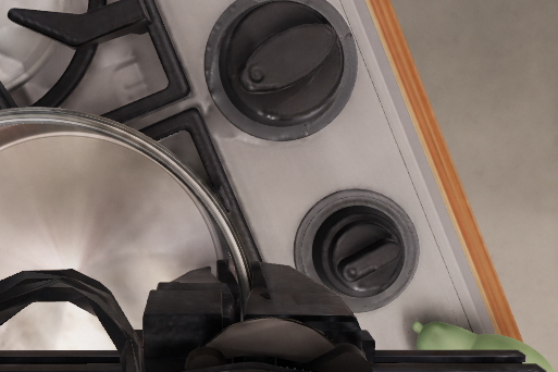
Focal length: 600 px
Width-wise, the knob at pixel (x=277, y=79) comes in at 4.6 centimeters.
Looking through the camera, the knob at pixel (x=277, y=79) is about 21.2 centimeters away.
